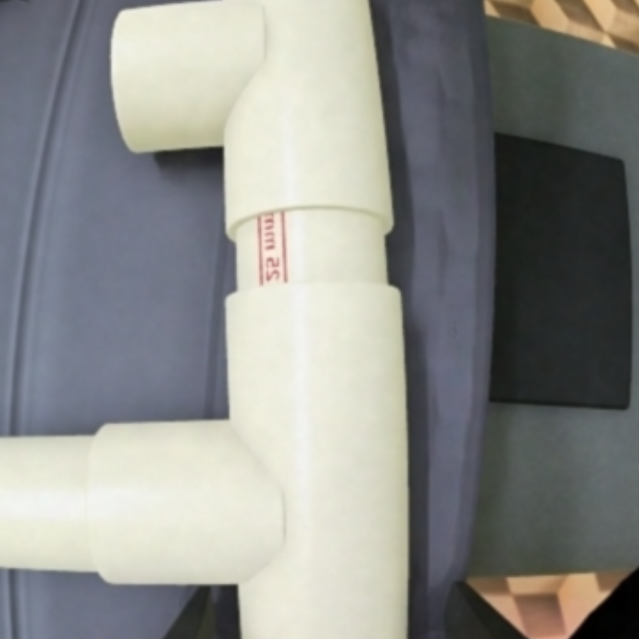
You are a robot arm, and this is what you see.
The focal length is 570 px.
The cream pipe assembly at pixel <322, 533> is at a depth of 0.100 meters.
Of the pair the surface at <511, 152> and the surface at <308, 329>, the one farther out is the surface at <511, 152>.
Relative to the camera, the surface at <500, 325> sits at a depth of 0.379 meters.
